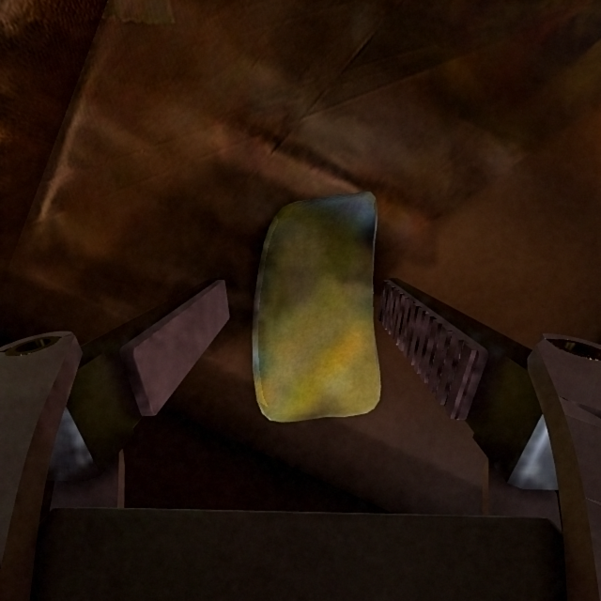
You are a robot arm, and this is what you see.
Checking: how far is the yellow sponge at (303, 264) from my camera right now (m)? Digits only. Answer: 0.095
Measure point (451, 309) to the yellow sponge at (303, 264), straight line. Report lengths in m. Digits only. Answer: 0.056
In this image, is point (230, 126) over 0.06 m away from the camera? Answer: Yep.
